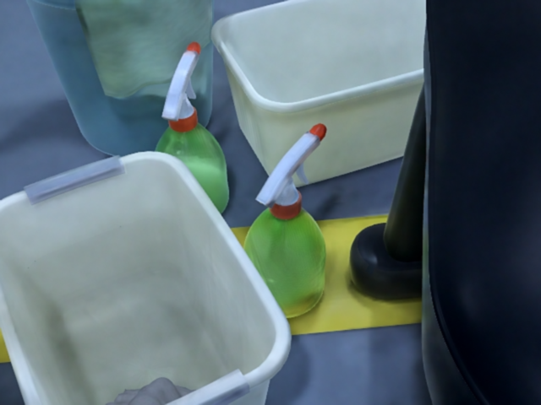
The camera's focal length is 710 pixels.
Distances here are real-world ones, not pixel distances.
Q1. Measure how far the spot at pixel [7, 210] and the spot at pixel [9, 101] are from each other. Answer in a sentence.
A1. The direct distance between the spot at pixel [7, 210] and the spot at pixel [9, 101] works out to 15.9 inches.

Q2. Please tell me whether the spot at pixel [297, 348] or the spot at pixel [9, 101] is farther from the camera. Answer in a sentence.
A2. Of the two, the spot at pixel [297, 348] and the spot at pixel [9, 101], the farther is the spot at pixel [9, 101].

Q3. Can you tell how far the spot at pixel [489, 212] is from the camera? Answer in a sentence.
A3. The scene depth at the spot at pixel [489, 212] is 8.9 inches.

